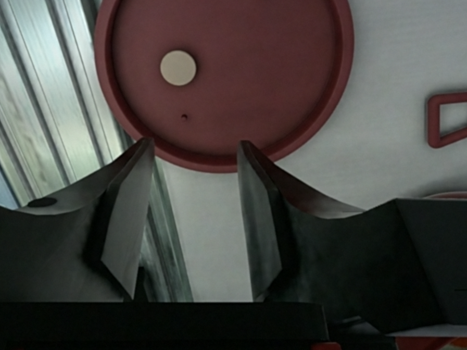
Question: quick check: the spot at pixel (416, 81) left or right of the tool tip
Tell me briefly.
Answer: Right, judging by the image.

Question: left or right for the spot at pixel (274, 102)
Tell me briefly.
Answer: Right, that's it.

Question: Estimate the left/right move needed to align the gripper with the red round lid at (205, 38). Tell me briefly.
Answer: 0.5 cm to the right or so.

